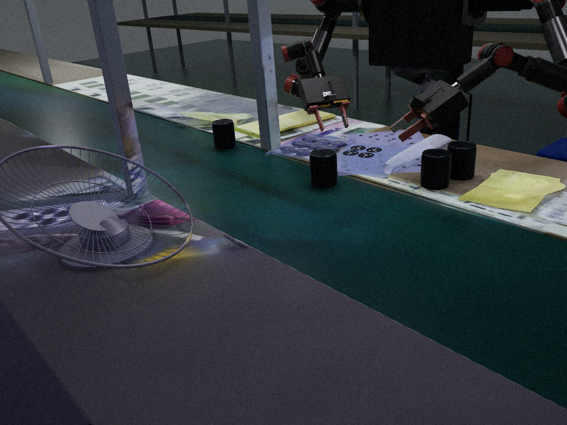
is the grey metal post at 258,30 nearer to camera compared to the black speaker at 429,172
No.

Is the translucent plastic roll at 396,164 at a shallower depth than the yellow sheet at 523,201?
No.

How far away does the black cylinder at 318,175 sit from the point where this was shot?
4.4 feet.

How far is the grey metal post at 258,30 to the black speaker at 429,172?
2.1 feet.

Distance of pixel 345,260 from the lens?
3.3 feet.

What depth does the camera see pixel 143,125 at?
6.8 feet.

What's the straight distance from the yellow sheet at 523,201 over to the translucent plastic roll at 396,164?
1.1 feet.

